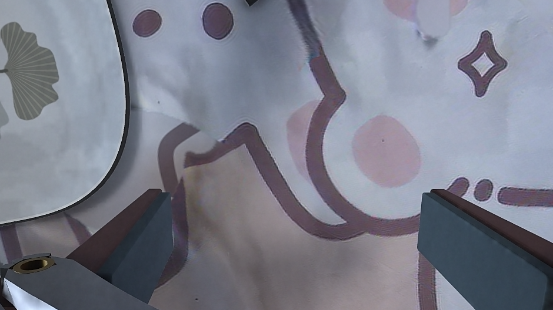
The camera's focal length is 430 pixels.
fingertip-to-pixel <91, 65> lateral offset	107 millimeters left
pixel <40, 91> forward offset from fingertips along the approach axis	122 millimeters
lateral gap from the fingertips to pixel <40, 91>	142 millimeters left
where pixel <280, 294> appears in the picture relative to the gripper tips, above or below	below
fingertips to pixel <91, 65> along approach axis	112 millimeters
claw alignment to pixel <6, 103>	165 millimeters left; 29 millimeters up
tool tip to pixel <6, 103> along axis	123 millimeters
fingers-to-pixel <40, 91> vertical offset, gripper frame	37 millimeters up
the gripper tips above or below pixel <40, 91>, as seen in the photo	below
